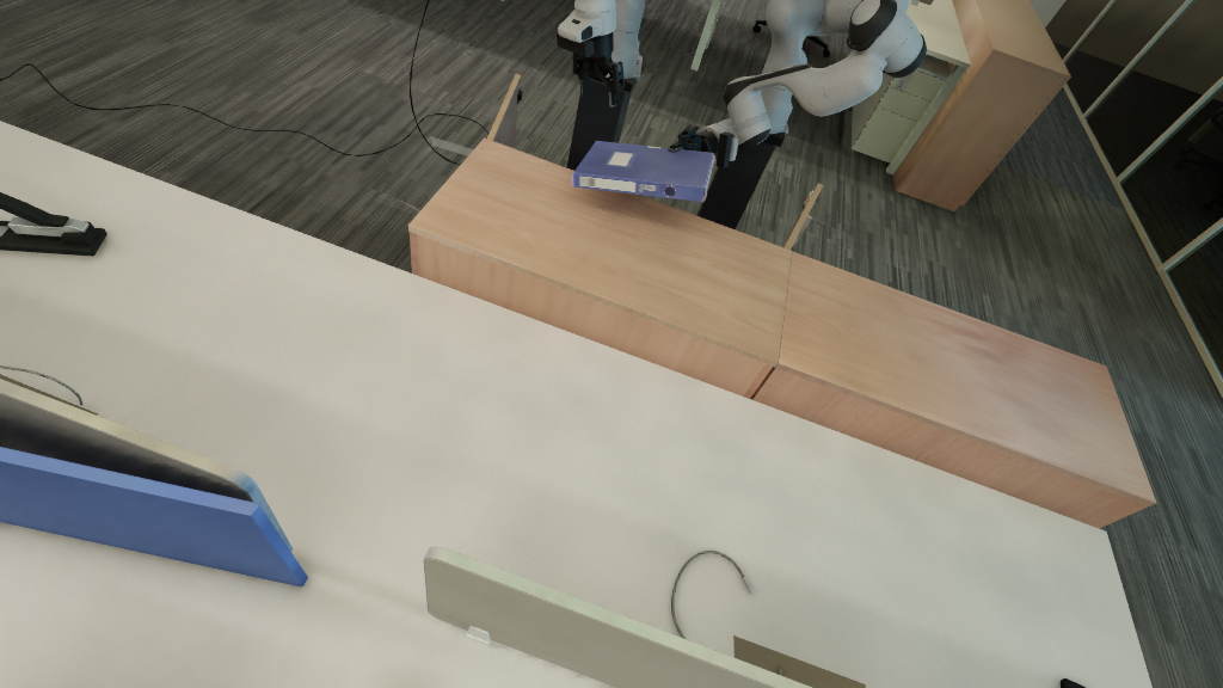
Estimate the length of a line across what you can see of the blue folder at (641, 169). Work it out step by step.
True size: about 32.4 cm
Endpoints: (580, 162), (710, 177)
Size in pixels = sqrt((710 - 580)^2 + (177 - 162)^2) = 131 px
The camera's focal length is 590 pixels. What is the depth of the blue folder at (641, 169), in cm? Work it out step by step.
Depth = focal length * true size / size in pixels = 590 * 32.4 / 131 = 145.9 cm
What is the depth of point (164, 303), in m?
1.262
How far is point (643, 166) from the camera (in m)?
1.468
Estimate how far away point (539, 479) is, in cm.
119.7
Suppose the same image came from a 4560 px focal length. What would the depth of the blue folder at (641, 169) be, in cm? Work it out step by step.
Depth = focal length * true size / size in pixels = 4560 * 32.4 / 131 = 1127.8 cm
